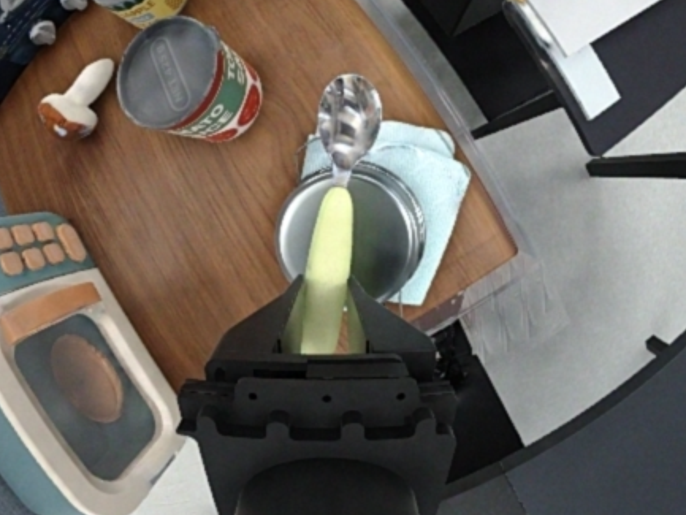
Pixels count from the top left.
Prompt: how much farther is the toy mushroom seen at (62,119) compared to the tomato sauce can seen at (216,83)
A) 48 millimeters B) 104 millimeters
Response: A

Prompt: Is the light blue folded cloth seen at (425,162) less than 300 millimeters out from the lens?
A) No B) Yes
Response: B

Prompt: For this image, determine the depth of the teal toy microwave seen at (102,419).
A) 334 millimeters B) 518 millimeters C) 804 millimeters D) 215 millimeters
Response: D

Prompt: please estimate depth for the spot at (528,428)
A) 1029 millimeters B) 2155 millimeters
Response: A

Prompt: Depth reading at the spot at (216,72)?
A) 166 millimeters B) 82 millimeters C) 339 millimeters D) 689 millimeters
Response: A

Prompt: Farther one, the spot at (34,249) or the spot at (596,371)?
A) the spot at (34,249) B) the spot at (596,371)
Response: B

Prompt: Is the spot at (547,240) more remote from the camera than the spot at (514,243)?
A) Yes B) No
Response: A

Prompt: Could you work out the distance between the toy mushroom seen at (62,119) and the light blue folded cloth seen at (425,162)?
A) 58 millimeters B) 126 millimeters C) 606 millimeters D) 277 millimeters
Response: D

